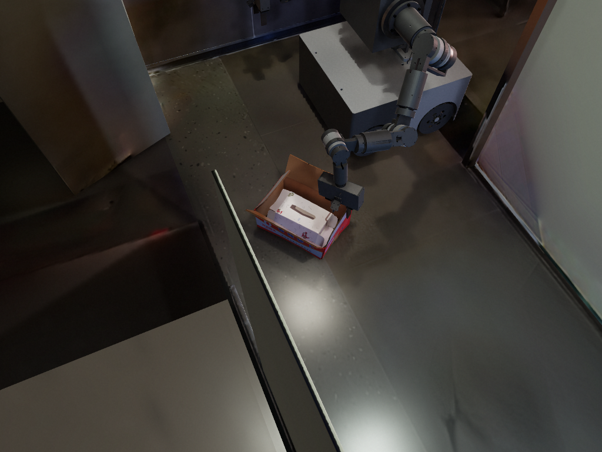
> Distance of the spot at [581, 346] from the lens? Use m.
about 1.70 m
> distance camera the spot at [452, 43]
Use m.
about 2.58 m
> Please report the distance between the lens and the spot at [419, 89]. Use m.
about 1.54 m
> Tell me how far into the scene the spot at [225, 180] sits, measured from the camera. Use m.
about 2.08 m
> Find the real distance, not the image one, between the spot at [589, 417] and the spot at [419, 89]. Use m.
about 1.24 m
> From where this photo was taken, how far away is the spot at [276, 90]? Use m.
about 2.38 m
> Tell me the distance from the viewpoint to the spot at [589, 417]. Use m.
about 1.57 m
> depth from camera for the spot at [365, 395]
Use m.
about 1.60 m
